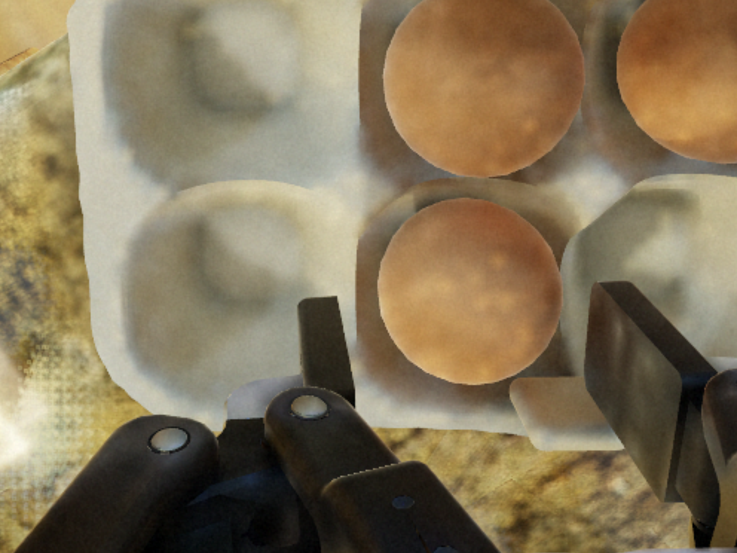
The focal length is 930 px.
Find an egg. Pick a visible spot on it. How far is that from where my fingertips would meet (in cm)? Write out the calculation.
Where the fingertips would meet: at (461, 329), depth ≈ 16.9 cm
Egg: at (488, 289), depth ≈ 16.9 cm
Forward = object depth - fingertip depth = 16.9 - 16.9 = 0.0 cm
Right of the fingertips ≈ 0.5 cm
Down from the fingertips ≈ -0.7 cm
Straight-line distance = √(forward² + right² + down²) = √(0.0² + 0.5² + (-0.7)²) = 0.9 cm
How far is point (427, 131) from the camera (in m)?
0.164
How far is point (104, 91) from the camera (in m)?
0.177
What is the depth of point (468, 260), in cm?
17.1
